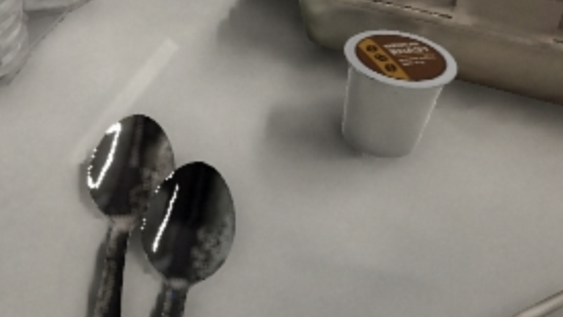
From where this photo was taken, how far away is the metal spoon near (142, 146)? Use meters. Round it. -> 0.34
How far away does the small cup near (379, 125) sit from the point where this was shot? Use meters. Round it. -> 0.37
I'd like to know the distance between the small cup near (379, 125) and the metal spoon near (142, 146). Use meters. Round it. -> 0.11
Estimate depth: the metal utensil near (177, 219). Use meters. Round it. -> 0.32
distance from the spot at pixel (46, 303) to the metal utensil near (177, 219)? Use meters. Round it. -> 0.06
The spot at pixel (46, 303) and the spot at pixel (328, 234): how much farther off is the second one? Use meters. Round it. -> 0.05
